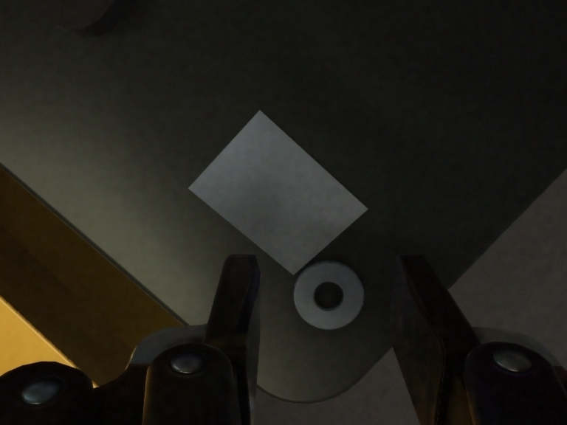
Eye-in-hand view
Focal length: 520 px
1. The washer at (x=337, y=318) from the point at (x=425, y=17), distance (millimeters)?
~85 mm
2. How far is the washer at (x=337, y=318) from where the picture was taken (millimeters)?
~147 mm
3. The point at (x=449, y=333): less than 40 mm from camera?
no
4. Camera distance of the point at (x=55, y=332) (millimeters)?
~196 mm
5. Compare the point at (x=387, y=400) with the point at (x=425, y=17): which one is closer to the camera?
the point at (x=425, y=17)
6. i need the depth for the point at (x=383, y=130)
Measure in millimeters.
~144 mm
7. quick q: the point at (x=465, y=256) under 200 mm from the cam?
yes
